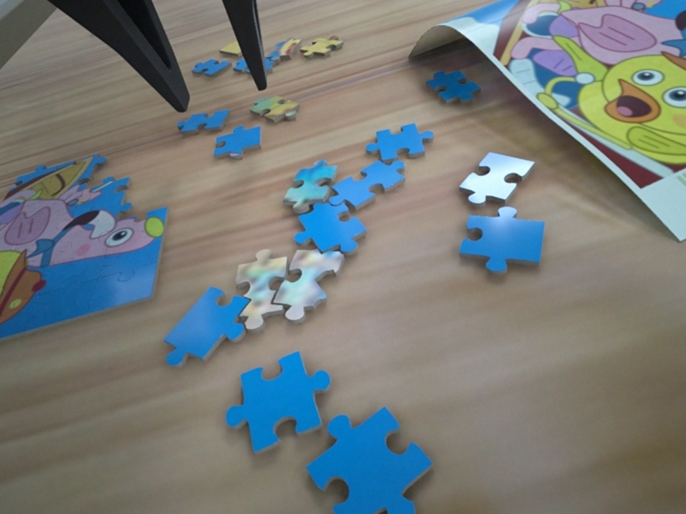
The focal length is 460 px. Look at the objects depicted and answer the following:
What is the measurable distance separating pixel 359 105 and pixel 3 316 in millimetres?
152

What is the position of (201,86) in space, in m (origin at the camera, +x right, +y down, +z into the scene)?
(-0.078, -0.094, 0.254)

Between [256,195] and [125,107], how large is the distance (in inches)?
5.51

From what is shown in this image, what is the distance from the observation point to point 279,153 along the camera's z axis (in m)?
0.185

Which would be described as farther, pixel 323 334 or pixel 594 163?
pixel 594 163

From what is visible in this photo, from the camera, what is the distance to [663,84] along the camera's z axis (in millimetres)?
140

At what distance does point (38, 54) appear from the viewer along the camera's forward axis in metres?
0.380

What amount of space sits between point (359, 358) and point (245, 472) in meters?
0.035

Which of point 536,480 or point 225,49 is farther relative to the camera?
point 225,49

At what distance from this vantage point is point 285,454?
97 mm

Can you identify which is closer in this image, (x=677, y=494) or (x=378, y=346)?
(x=677, y=494)

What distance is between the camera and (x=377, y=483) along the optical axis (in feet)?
0.286

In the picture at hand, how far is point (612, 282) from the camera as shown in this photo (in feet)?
0.359

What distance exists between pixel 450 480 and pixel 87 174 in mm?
193

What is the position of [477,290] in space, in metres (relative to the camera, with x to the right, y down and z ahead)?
(0.034, 0.009, 0.116)

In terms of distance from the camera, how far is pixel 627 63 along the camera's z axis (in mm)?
148

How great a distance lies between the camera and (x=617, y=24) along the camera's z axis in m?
0.159
